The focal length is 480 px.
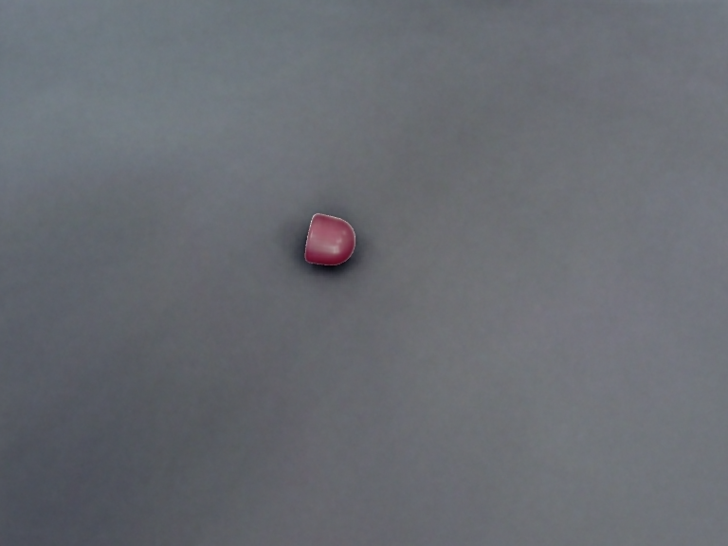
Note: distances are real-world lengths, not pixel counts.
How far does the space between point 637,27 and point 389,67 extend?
11.8 centimetres

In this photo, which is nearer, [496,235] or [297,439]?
[297,439]

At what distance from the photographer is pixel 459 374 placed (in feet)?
0.36

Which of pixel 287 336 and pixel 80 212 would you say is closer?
pixel 287 336

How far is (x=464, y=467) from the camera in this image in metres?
0.10

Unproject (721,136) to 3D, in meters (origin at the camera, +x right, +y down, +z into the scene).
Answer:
(0.124, -0.048, 0.168)

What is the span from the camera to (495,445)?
0.10 meters

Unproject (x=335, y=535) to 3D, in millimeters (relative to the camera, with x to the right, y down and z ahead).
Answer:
(-5, 48, 89)

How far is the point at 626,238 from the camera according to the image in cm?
13.7

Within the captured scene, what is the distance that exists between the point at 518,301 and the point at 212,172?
9.7 cm

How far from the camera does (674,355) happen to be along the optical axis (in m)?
0.12

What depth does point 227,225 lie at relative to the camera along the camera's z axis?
0.14 meters

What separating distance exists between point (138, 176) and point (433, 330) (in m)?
0.10

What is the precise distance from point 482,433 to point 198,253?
8.4 centimetres

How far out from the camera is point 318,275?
0.13 m

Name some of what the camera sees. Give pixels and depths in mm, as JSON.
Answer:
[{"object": "red candy", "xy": [332, 244], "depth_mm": 119}]

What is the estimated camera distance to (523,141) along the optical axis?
0.533 feet

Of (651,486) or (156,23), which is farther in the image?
(156,23)
